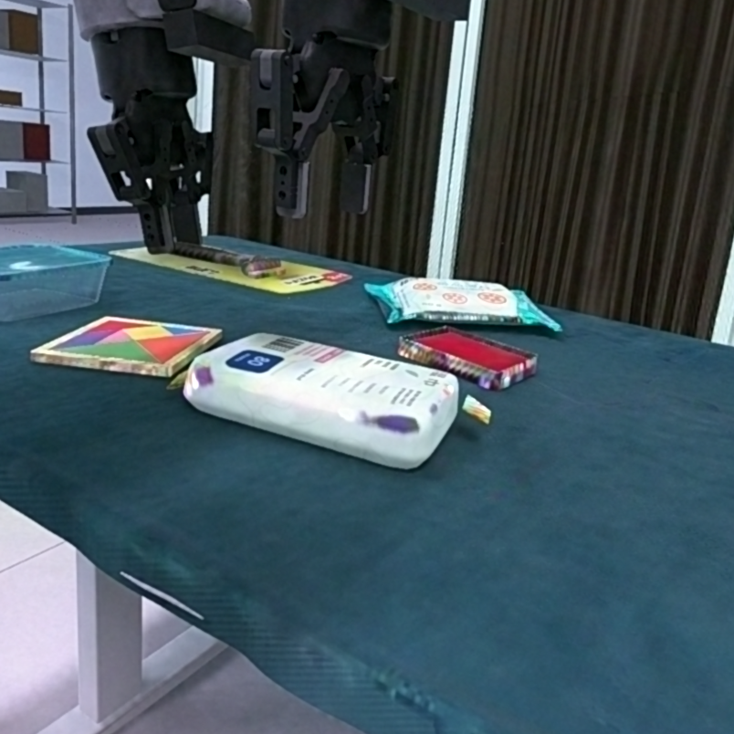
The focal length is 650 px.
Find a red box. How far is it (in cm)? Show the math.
Position in the image: (487, 372)
Endpoints: (402, 336), (528, 376)
Size in the image = √((528 - 402)² + (376 - 336)²) = 132 px
Actual size ≈ 13.0 cm
Depth = focal length × actual size / size in the image = 650 × 13.0 / 132 = 64.0 cm
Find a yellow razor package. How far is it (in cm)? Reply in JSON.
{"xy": [270, 277], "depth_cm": 50.4}
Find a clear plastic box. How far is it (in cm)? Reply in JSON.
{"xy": [39, 292], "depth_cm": 64.4}
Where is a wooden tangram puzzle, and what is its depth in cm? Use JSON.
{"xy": [206, 340], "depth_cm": 61.4}
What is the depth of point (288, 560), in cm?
32.2
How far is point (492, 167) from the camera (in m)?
1.120
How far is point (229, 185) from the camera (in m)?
1.258
